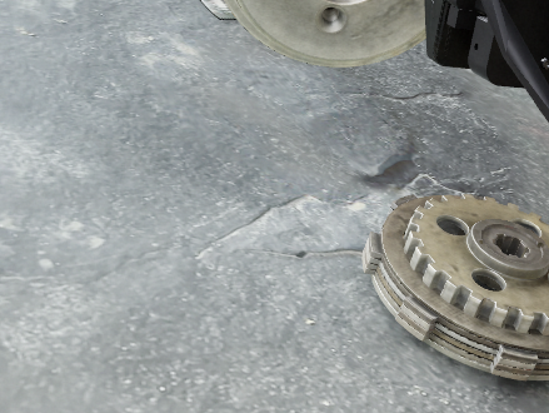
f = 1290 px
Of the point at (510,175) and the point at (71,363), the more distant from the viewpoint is the point at (510,175).
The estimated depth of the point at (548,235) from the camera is 0.577 meters.
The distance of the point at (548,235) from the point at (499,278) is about 0.052 meters.
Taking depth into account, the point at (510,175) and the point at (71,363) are 0.294 meters apart.
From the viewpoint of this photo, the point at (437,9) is 0.432 meters away.
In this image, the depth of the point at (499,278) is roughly 0.538 meters.
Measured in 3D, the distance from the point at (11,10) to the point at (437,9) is 0.308 meters.
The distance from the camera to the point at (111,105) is 0.623 meters.
